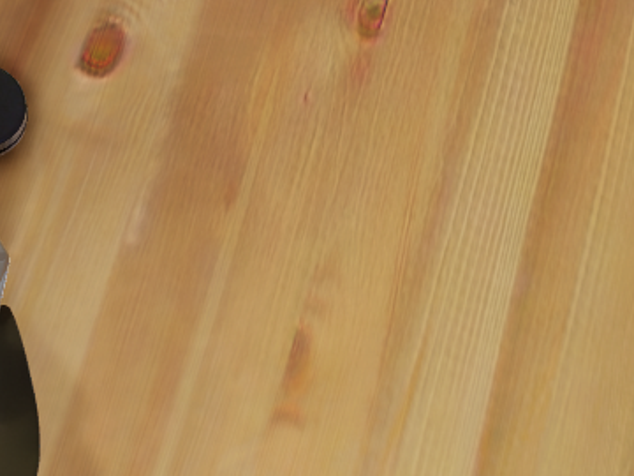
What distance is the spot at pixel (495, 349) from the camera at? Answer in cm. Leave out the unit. 59.1
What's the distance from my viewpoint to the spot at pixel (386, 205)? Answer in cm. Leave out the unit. 58.7
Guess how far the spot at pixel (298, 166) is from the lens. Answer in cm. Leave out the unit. 57.6
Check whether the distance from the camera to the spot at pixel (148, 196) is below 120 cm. Yep.
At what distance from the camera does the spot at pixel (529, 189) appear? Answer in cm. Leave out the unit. 61.5
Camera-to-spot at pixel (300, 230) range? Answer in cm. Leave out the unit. 57.0
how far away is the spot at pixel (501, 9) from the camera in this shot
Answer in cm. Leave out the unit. 63.0
